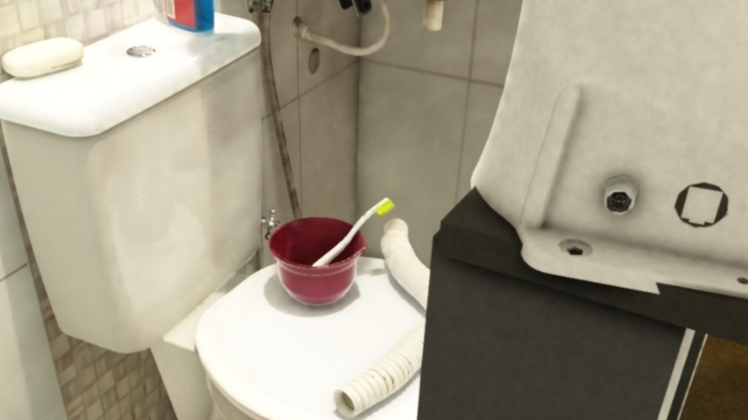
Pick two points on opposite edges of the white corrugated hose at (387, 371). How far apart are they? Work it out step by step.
Real size ≈ 4.2 cm
Opposite edges: (378, 360), (400, 387)
Apparent size = √((400 - 378)² + (387 - 360)²) = 35 px
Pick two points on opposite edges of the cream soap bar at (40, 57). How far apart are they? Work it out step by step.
Real size ≈ 9.5 cm
Opposite edges: (3, 67), (83, 47)
Apparent size = √((83 - 3)² + (67 - 47)²) = 82 px
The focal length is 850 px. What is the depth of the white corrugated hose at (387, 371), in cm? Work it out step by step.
Distance from the camera = focal length × real size / apparent size = 850 × 4.2 / 35 = 102.0 cm
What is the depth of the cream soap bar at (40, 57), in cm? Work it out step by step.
Distance from the camera = focal length × real size / apparent size = 850 × 9.5 / 82 = 98.5 cm
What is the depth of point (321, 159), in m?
1.78
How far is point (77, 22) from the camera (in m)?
1.08
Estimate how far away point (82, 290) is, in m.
1.09
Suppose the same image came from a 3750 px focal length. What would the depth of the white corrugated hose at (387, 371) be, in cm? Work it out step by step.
Distance from the camera = focal length × real size / apparent size = 3750 × 4.2 / 35 = 450.0 cm
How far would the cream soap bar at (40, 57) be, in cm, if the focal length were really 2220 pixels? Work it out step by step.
Distance from the camera = focal length × real size / apparent size = 2220 × 9.5 / 82 = 257.2 cm
